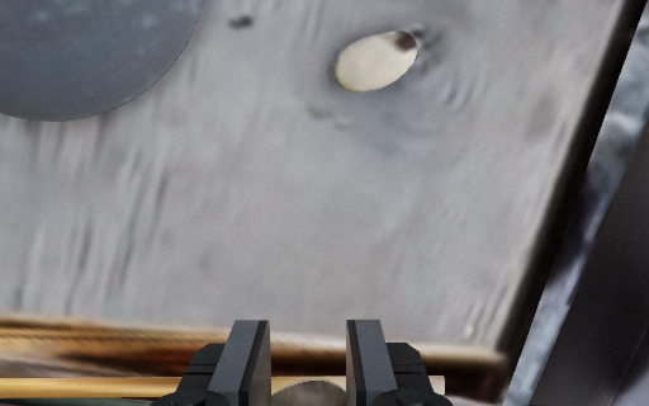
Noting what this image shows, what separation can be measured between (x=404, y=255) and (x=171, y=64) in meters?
0.09

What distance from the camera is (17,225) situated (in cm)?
23.9

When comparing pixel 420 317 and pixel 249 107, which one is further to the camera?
pixel 420 317

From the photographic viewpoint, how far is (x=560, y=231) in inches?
9.51

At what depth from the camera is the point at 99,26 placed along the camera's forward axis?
0.21 metres

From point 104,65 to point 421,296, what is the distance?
122mm

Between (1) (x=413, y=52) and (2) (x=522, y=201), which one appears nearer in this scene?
(1) (x=413, y=52)

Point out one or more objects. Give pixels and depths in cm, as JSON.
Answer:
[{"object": "stone", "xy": [398, 55], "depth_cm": 21.2}]

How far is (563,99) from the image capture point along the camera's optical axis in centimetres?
23.1

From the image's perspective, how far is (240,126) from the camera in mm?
230

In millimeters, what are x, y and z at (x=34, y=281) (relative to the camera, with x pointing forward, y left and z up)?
(246, 94, -25)

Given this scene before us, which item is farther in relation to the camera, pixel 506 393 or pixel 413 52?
pixel 506 393

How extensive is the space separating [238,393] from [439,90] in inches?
5.32

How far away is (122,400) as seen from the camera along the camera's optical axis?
0.25 meters

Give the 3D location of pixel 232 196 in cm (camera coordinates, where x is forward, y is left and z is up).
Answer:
(23.6, 2.9, 0.2)

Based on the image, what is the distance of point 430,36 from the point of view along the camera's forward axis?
0.733 feet

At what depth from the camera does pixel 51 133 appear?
0.754 ft

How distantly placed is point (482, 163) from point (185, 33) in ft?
0.32
